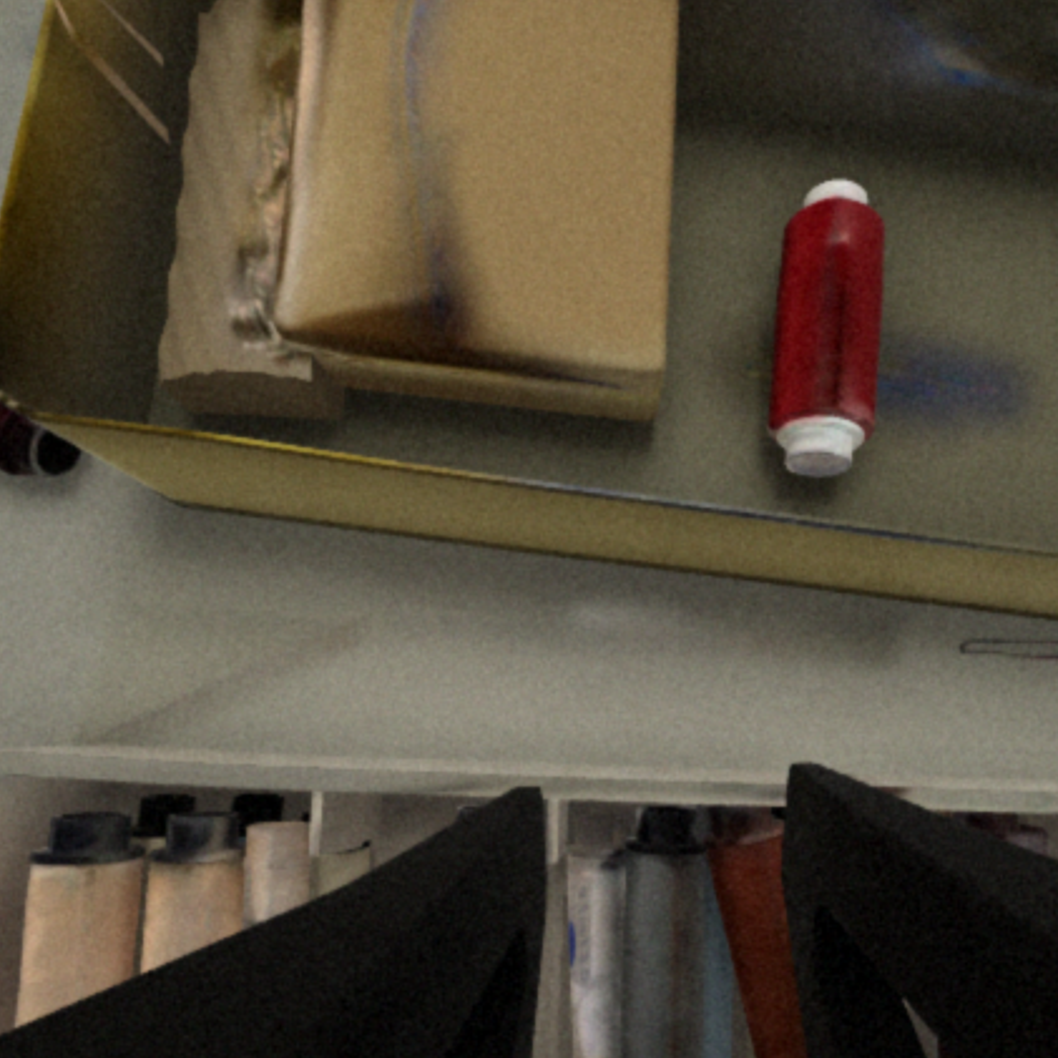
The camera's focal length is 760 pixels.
| lens-to-large red thread spool at (845,237) distance | 15.0 centimetres |
| lens-to-grey thread spool at (674,1056) distance | 12.4 centimetres |
| distance from the grey thread spool at (674,1056) to the large red thread spool at (845,237) | 15.3 centimetres |
| the large red thread spool at (845,237) long side | 6.0 centimetres |
| the large red thread spool at (845,237) breadth | 2.1 centimetres |
